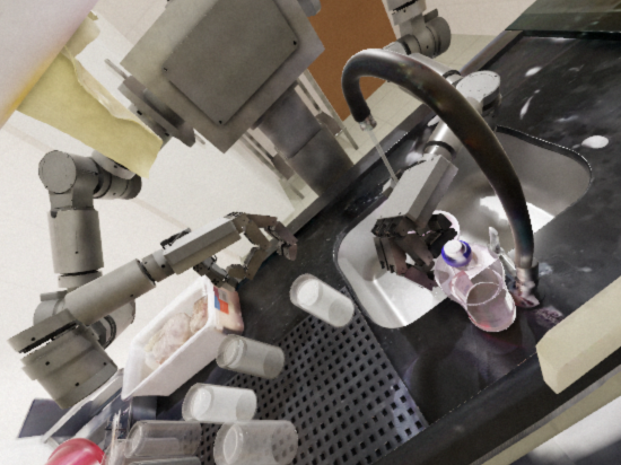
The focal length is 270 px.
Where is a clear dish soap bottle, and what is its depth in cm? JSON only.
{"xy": [481, 266], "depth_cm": 25.3}
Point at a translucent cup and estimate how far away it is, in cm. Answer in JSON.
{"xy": [194, 404], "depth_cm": 46.5}
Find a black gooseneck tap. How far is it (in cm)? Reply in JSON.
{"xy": [436, 84], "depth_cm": 19.5}
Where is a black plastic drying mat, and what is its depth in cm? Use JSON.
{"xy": [352, 356], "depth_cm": 47.6}
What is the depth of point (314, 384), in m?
0.492
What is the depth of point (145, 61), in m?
0.468
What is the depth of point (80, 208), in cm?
53.4
